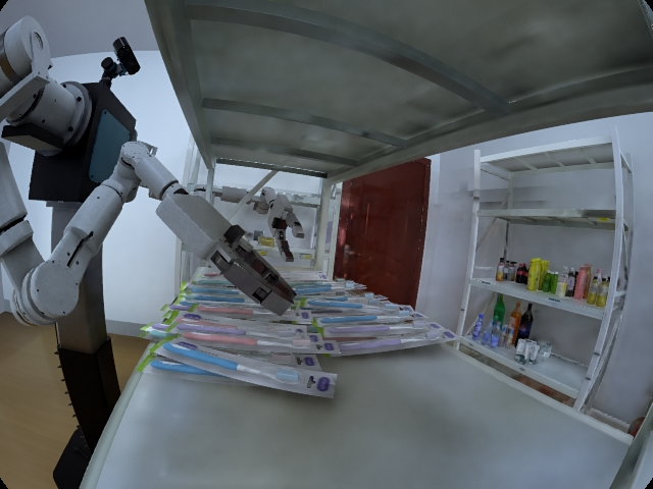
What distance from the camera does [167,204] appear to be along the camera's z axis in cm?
39.9

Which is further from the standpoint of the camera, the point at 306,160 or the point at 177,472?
the point at 306,160

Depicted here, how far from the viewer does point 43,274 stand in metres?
0.237

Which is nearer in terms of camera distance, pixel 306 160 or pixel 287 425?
pixel 287 425

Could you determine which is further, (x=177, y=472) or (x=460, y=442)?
(x=460, y=442)

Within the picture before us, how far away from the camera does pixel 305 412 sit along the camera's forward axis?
247mm

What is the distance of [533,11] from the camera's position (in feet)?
0.458

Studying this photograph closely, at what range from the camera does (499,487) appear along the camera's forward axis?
12.8cm

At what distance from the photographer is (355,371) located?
0.348m

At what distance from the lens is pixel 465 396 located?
0.279 meters

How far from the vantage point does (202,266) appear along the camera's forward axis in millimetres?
976

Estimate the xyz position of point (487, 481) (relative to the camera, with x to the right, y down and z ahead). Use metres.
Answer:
(0.131, 0.194, 0.139)

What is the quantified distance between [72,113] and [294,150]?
1.957ft

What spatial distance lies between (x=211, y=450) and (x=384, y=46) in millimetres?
423

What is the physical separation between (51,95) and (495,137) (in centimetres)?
77.3

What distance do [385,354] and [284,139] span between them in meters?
0.577

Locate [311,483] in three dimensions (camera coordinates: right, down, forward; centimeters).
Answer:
(-1.1, 17.8, 15.2)
